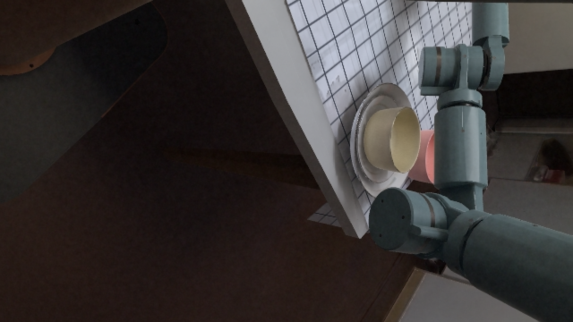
(1) Distance from pixel column 255, row 115 to pixel column 364, row 280? Measure in centimeters. Number only.
Solution: 114.5
(2) Distance from pixel column 334, row 260 to the beige bowl seen at column 389, row 145? Measure in centimeters. Number only.
Solution: 133.8
(3) Distance from pixel column 86, row 190 to pixel column 224, row 285? Measure in centimeters. Number only.
Solution: 59.9
(4) Distance from pixel column 418, row 93 to pixel column 26, row 318? Measure in centimeters. Number only.
Solution: 107.4
